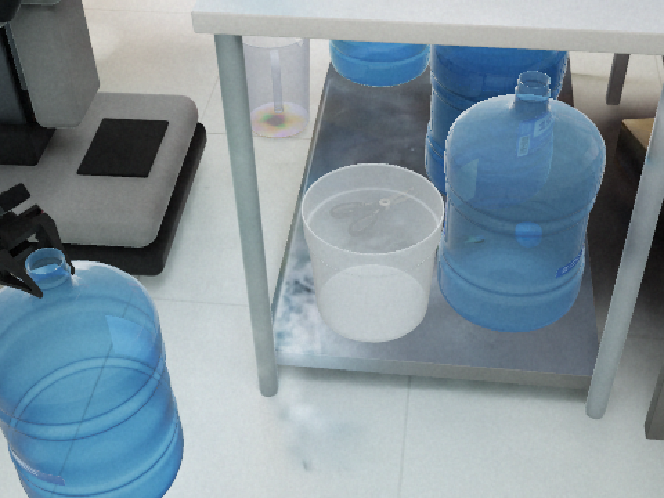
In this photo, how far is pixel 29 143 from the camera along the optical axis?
6.528 feet

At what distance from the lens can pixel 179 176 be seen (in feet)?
6.993

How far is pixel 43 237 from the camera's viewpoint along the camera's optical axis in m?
1.336

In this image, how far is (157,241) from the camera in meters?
1.974

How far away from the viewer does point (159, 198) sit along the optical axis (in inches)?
77.52

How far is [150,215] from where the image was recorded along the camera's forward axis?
75.67 inches

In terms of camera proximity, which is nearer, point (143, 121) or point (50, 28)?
point (50, 28)

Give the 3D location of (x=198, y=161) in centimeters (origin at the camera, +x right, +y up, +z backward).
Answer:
(-30.9, 20.3, -223.2)

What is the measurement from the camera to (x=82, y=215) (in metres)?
1.914

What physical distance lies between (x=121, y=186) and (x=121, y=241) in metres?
0.122

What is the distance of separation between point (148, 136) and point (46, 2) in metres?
0.416

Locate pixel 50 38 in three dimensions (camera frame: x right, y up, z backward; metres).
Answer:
(-0.524, 0.393, -1.805)

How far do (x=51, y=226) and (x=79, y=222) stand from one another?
0.599 metres

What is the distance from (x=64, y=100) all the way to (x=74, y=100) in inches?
0.76

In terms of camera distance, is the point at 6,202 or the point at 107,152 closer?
the point at 6,202

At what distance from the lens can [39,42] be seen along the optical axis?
181.2cm
